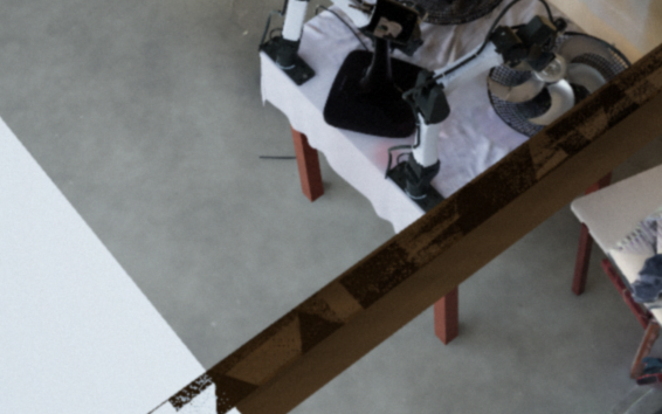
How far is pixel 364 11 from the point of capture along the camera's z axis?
360.5 centimetres

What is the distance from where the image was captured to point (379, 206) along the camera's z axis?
3.95 m

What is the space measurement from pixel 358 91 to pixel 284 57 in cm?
26.1

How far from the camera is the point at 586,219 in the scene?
4.08 m

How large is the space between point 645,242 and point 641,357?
0.38 metres

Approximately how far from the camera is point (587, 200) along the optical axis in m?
4.12

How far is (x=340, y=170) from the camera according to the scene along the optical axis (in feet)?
13.29

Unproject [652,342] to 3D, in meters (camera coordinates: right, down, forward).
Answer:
(0.979, 0.412, 4.028)

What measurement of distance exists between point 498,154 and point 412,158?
0.31 meters

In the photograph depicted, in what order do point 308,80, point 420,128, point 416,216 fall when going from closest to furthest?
1. point 420,128
2. point 416,216
3. point 308,80

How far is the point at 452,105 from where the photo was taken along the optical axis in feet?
12.83

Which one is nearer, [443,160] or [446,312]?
[443,160]

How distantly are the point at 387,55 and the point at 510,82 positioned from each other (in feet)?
1.41

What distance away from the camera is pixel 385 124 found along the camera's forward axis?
151.50 inches

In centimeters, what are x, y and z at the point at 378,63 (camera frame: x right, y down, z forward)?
(13.5, -40.8, 375.8)

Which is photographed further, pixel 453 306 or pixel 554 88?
pixel 453 306

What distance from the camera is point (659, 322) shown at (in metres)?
3.89
